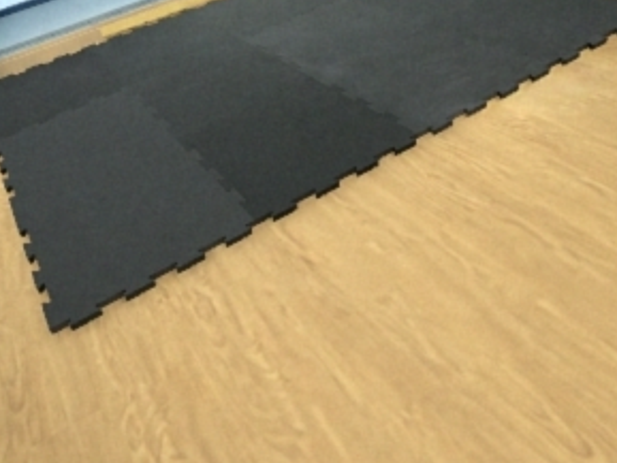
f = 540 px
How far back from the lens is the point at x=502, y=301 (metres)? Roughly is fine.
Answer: About 1.0 m.
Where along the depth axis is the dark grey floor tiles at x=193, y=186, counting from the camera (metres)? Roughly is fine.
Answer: About 1.3 m.
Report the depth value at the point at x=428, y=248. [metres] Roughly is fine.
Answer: About 1.1 m.
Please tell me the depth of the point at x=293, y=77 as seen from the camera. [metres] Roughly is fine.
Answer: About 1.7 m.
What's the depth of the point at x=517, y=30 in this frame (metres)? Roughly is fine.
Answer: About 1.7 m.
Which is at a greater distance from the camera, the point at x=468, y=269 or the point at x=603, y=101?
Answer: The point at x=603, y=101.
